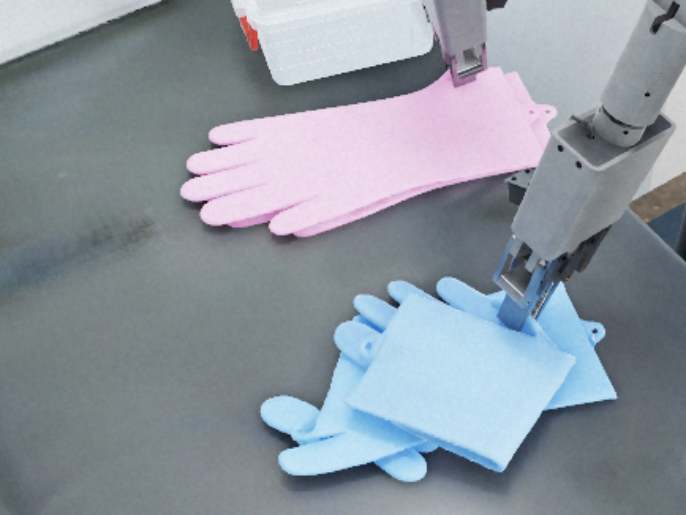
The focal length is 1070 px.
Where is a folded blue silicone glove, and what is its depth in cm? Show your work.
Pixel: (429, 378)
Edge pixels: (354, 320), (546, 405)
Size in the image = sqrt((546 - 354)^2 + (405 - 320)^2) = 210 px
True size: about 17.1 cm
Depth = focal length * true size / size in the image = 1070 * 17.1 / 210 = 87.1 cm
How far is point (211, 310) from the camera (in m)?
0.903
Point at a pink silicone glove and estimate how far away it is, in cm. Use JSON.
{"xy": [365, 212], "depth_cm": 96.5}
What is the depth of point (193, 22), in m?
1.127
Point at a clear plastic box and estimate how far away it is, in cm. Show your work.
Pixel: (359, 37)
Edge pixels: (248, 42), (432, 42)
Size in the image = 432 - 248 = 184 px
True size: about 18.4 cm
Depth = focal length * true size / size in the image = 1070 * 18.4 / 184 = 107.0 cm
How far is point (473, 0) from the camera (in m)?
0.857
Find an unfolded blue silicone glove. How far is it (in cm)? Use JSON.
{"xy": [335, 421], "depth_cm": 81.2}
